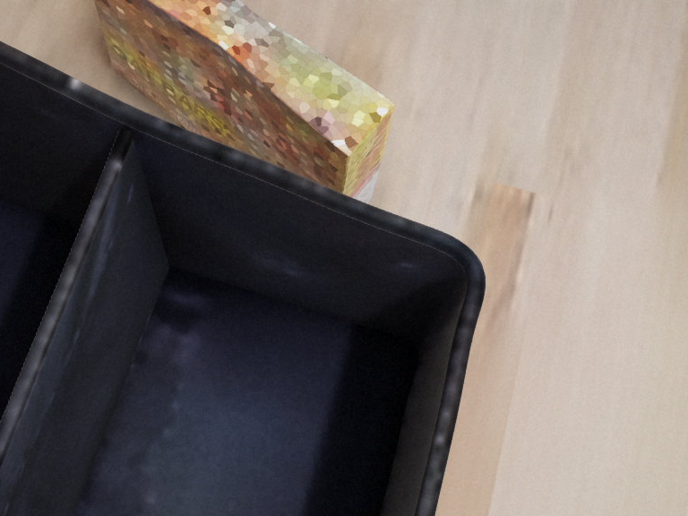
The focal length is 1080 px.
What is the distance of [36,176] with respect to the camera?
521 millimetres

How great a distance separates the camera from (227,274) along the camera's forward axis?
55.7 cm

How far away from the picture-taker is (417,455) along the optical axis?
455 millimetres

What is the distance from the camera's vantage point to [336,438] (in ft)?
1.801

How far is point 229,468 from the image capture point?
541mm

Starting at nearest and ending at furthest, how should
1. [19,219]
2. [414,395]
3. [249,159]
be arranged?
[249,159], [414,395], [19,219]

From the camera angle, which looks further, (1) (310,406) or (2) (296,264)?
(1) (310,406)

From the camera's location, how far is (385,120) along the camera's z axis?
498 mm

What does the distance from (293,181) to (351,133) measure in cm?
7.3

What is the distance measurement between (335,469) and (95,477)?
11.8 centimetres

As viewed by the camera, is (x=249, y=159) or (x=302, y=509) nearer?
(x=249, y=159)

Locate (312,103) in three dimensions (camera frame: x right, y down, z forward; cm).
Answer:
(-1.4, -7.0, 49.1)

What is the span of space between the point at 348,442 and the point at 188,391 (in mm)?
85

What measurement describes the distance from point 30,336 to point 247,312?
4.36 inches

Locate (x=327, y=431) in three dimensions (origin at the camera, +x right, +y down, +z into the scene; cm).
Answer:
(-0.8, 8.8, 55.0)

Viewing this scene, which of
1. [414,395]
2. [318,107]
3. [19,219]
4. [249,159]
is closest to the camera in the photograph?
[249,159]

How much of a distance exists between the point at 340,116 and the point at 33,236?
189 millimetres

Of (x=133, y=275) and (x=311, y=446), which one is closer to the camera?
(x=133, y=275)

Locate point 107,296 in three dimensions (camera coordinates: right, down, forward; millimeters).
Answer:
(-100, 16, 460)

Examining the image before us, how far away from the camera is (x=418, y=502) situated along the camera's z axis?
1.335 feet

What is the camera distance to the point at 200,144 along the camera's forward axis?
41.7 centimetres

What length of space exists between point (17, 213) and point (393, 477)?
0.241 meters

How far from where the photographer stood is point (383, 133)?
1.682ft
